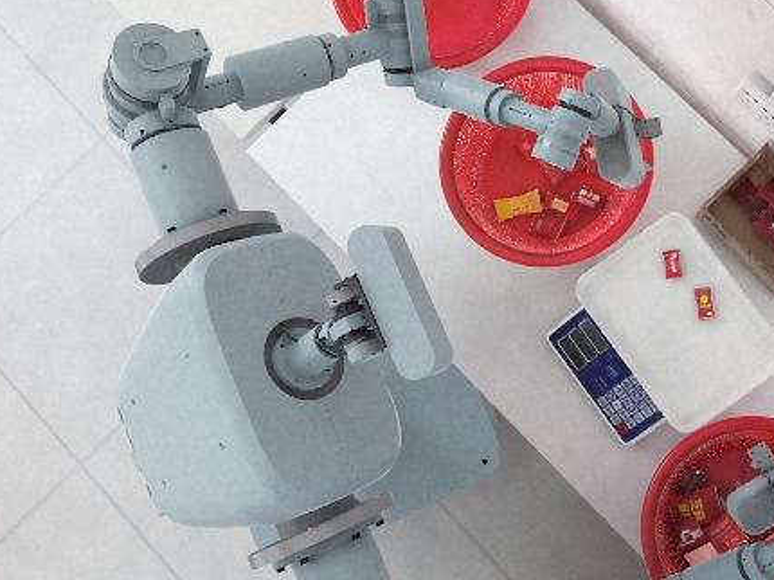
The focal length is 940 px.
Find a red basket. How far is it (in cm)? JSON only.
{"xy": [461, 195], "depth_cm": 154.9}
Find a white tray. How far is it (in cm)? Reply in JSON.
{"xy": [704, 373], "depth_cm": 148.2}
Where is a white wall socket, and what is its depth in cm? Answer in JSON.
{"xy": [765, 110], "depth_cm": 138.3}
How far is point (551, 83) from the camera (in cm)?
159.0
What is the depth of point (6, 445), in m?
2.411
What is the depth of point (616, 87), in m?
1.281
